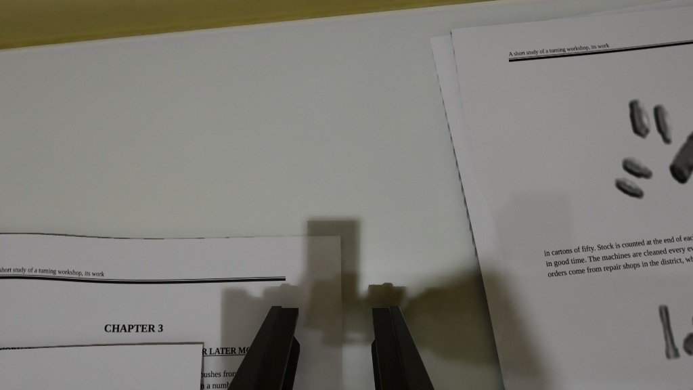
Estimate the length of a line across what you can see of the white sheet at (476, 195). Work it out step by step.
Actual span ≈ 16.0 cm
Edge pixels: (442, 36), (504, 324)
Span in the image = √((504 − 442)² + (324 − 36)²) = 295 px
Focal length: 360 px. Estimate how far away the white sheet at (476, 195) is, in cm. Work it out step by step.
Depth = focal length × actual span ÷ span in the image = 360 × 16.0 ÷ 295 = 19.5 cm
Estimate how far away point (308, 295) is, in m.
0.185
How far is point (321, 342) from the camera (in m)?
0.182
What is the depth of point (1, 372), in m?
0.177
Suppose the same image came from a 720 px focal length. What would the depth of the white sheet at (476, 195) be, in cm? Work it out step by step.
Depth = focal length × actual span ÷ span in the image = 720 × 16.0 ÷ 295 = 39.1 cm
